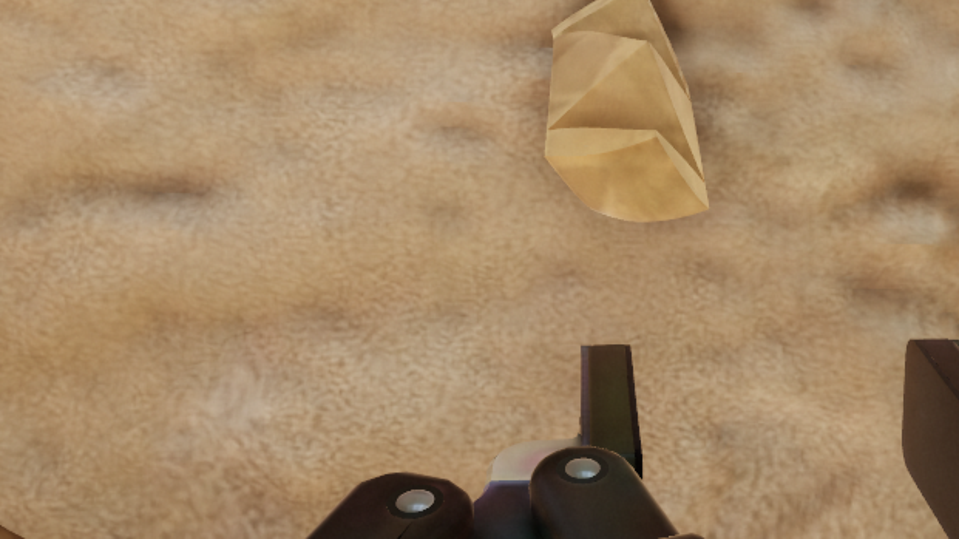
Does the end effector have to travel left to line up with the tan faceted block at (652, 150)? yes
Which direction and how far sideways to align the fingertips with the spot at (104, 419)? Round it. Reply in plain English. About 0.14 metres left.
What depth would a depth sensor at the camera report for the tan faceted block at (652, 150)? Round it. Reply in plain English. Somewhere near 0.19 metres.
